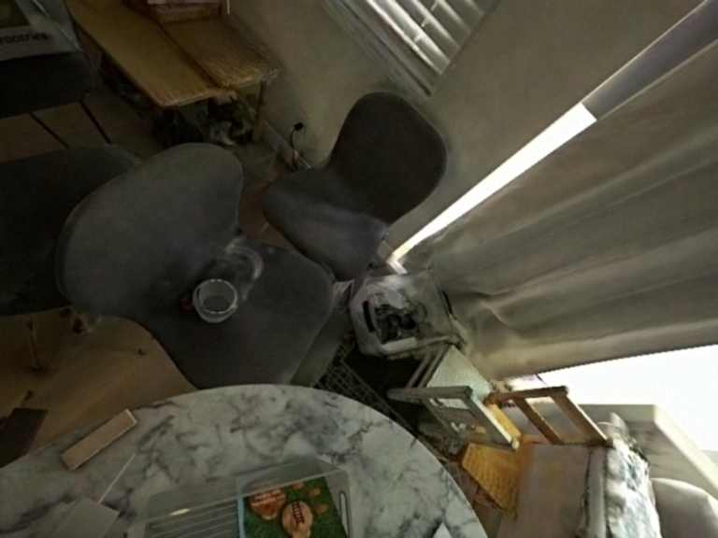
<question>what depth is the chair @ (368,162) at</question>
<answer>1146 millimetres.</answer>
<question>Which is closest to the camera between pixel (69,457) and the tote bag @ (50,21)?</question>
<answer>Pixel (69,457).</answer>
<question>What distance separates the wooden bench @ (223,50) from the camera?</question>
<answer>1165 millimetres.</answer>
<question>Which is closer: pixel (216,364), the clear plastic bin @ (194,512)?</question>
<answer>The clear plastic bin @ (194,512).</answer>
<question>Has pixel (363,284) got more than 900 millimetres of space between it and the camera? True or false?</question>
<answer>True.</answer>
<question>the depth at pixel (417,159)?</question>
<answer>1049 millimetres.</answer>
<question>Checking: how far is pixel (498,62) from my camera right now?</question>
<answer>859 millimetres.</answer>
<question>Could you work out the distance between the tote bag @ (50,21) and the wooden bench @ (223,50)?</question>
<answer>514 millimetres.</answer>
